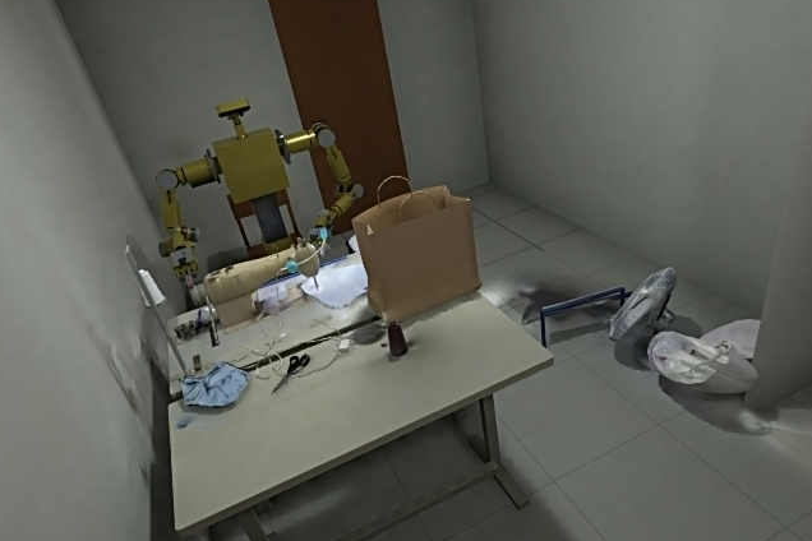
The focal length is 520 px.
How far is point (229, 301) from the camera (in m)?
2.116
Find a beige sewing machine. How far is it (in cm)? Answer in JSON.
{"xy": [239, 280], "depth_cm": 208.1}
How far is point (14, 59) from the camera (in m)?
1.996
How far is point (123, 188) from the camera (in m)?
3.241
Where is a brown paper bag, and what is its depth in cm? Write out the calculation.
Location: (397, 257)
Opposite edges: (361, 256), (473, 233)
Apparent size = √((473 − 361)² + (256 − 233)²) = 114 px
Real size ≈ 43.1 cm
Distance from the camera = focal length × real size / apparent size = 520 × 43.1 / 114 = 196.6 cm
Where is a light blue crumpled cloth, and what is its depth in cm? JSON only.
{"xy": [224, 384], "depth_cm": 178.3}
